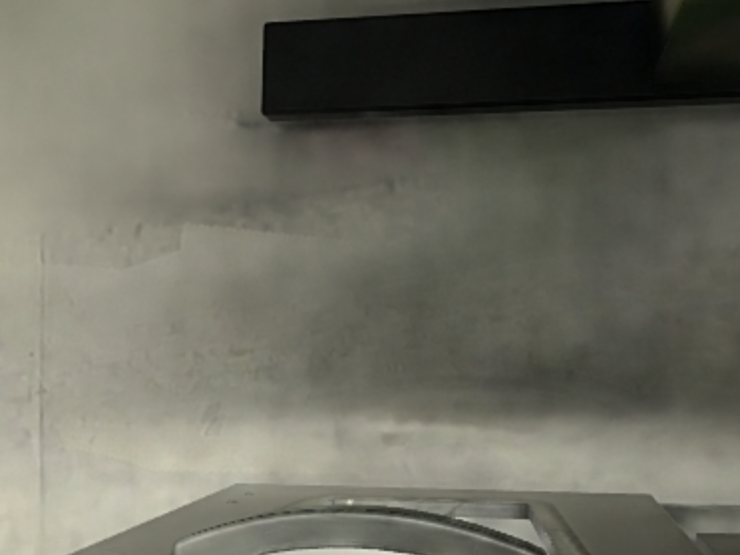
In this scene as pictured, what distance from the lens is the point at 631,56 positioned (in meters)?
0.605

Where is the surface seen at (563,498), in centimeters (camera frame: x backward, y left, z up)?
(-53.8, -10.9, -12.4)

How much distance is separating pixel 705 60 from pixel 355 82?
224mm

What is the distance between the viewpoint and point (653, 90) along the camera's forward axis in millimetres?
601

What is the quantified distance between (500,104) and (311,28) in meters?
0.143

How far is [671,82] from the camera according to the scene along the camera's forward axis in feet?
1.967

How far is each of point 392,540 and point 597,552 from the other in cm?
12.0

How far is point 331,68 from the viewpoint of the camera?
638mm

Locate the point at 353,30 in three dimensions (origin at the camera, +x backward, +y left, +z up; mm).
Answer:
(-637, 12, 171)

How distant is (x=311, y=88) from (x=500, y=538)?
0.405 metres

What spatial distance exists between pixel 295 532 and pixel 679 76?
0.407 m

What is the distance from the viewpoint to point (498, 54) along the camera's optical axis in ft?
2.032

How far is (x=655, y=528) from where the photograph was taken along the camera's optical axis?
17.53 inches

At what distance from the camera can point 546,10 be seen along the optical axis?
0.617 meters

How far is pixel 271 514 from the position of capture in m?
0.318

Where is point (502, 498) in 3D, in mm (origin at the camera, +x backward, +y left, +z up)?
(-537, -74, -124)

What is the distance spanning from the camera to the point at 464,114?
25.21 inches

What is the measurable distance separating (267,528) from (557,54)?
40.8 centimetres
